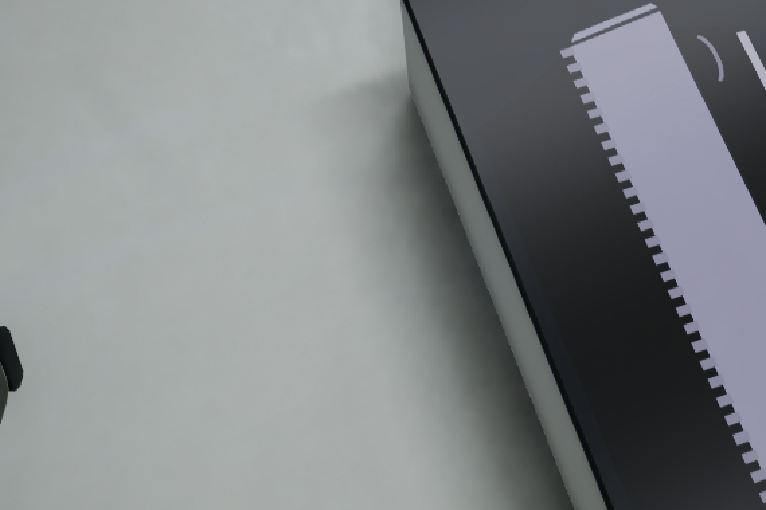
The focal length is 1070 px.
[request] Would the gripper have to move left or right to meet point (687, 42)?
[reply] right
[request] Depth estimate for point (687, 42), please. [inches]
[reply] 5.2 inches
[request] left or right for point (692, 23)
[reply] right
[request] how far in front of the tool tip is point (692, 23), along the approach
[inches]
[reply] 2.3 inches
